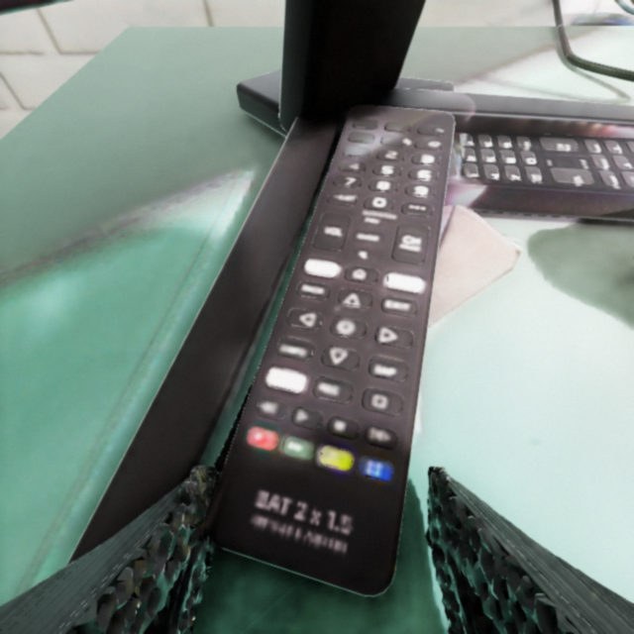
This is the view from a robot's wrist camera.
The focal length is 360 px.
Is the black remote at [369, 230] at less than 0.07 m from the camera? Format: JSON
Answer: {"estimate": false}
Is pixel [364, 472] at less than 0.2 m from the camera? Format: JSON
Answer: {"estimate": true}
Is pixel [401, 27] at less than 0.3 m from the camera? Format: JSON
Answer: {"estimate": true}
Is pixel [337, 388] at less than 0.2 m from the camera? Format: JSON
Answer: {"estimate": true}
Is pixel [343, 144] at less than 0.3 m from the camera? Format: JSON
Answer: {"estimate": true}
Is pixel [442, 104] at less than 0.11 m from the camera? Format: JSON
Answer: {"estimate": false}
